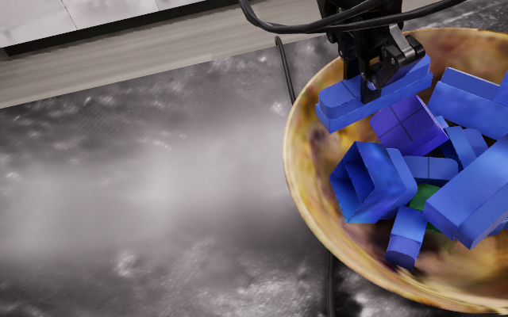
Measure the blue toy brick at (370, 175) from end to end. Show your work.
Real size ≈ 9.4 cm
Edge pixels: (356, 141), (388, 219)
Size in pixels = √((388 - 356)² + (219 - 141)²) = 84 px
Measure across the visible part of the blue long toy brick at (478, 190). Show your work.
Real size ≈ 6.1 cm
Edge pixels: (461, 170), (503, 220)
Size in pixels = √((503 - 461)² + (220 - 170)²) = 65 px
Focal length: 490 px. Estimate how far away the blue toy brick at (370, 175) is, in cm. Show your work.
Distance = focal length × real size / size in pixels = 490 × 9.4 / 84 = 54.8 cm
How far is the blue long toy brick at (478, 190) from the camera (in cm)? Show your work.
Distance = focal length × real size / size in pixels = 490 × 6.1 / 65 = 46.0 cm
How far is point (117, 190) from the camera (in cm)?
62.9
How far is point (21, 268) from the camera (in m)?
0.582
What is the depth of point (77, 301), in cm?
54.6
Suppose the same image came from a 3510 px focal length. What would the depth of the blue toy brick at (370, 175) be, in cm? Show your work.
Distance = focal length × real size / size in pixels = 3510 × 9.4 / 84 = 392.8 cm
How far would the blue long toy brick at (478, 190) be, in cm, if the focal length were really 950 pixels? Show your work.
Distance = focal length × real size / size in pixels = 950 × 6.1 / 65 = 89.2 cm
